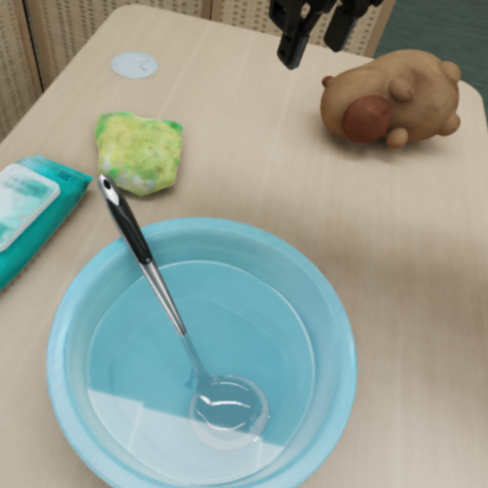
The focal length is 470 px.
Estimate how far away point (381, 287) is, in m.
0.558
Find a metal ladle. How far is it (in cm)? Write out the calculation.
Location: (140, 248)
Endpoints: (101, 174), (181, 335)
Span in the image = sqrt((181 - 101)^2 + (335 - 174)^2) = 180 px
Physical span: about 17.0 cm
Depth = focal length * physical span / span in the image = 470 * 17.0 / 180 = 44.4 cm
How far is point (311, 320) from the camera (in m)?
0.453
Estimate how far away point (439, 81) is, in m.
0.645
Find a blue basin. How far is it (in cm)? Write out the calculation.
Location: (243, 439)
Endpoints: (46, 366), (357, 366)
Span in the image = 357 - 46 = 311 px
Physical span: about 25.3 cm
Depth = focal length * physical span / span in the image = 470 * 25.3 / 311 = 38.2 cm
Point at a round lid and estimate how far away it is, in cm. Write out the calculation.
Location: (137, 65)
Endpoints: (110, 65), (158, 65)
Span in the image = 158 - 110 = 48 px
Physical span: about 7.8 cm
Depth = focal length * physical span / span in the image = 470 * 7.8 / 48 = 76.4 cm
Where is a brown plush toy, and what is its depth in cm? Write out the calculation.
Location: (425, 94)
Endpoints: (321, 97), (459, 99)
Span in the image = sqrt((459 - 321)^2 + (99 - 97)^2) = 138 px
Physical span: about 19.2 cm
Depth = focal length * physical span / span in the image = 470 * 19.2 / 138 = 65.4 cm
